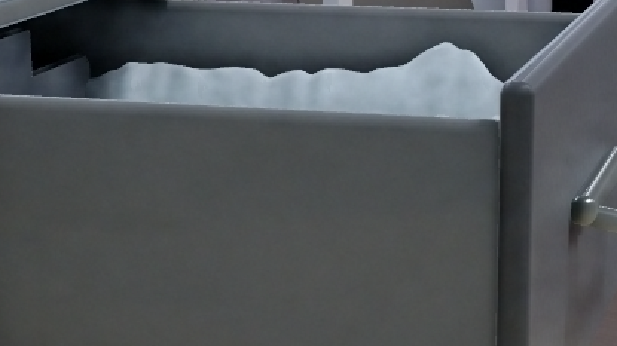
- Estimate depth: the spot at pixel column 189, row 199. Reply in plain English.
- The picture puts the spot at pixel column 189, row 199 at a depth of 0.258 meters.
- farther from camera: the spot at pixel column 347, row 244 than the spot at pixel column 486, row 48?
- No.
- Distance from camera: which is greater, the spot at pixel column 265, row 70 or the spot at pixel column 565, row 318? Reply in plain English.
- Of the spot at pixel column 265, row 70 and the spot at pixel column 565, row 318, the camera is farther from the spot at pixel column 265, row 70.
- Find the depth of the spot at pixel column 207, row 20. Reply in plain English.
- From the lens, the spot at pixel column 207, row 20 is about 0.362 meters away.
- What is the direct line distance between the spot at pixel column 565, row 318 and the spot at pixel column 207, row 20? Reply in plain English.
- A string stretched from the spot at pixel column 565, row 318 to the spot at pixel column 207, row 20 would measure 0.117 meters.
- How much distance separates the camera from the spot at pixel column 518, row 266? Reply in plain English.
- The estimated depth of the spot at pixel column 518, row 266 from the camera is 0.244 meters.
